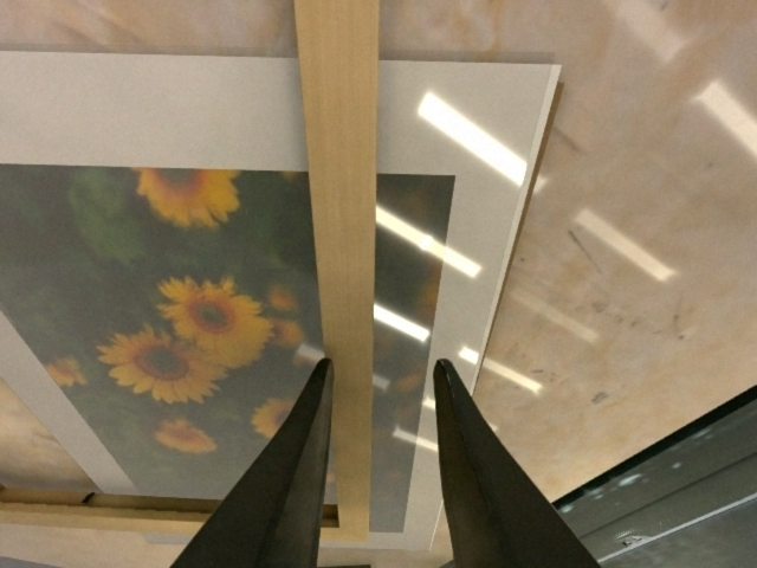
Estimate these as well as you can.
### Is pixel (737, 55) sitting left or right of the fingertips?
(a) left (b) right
(b)

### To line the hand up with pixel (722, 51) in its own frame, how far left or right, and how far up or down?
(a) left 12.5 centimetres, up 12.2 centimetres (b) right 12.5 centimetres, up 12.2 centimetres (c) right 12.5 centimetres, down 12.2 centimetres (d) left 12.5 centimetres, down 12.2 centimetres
(b)

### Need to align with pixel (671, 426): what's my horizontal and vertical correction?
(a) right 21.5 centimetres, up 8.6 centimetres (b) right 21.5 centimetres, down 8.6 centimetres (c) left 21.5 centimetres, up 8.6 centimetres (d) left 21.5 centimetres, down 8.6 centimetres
(b)

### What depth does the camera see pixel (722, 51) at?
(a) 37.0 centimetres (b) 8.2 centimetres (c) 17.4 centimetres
(b)

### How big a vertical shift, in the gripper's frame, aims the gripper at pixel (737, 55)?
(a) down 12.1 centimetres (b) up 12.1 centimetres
(b)

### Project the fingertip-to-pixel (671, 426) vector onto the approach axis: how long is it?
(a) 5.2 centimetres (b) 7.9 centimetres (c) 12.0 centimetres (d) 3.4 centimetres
(d)

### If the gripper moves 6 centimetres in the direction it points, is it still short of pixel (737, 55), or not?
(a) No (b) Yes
(a)

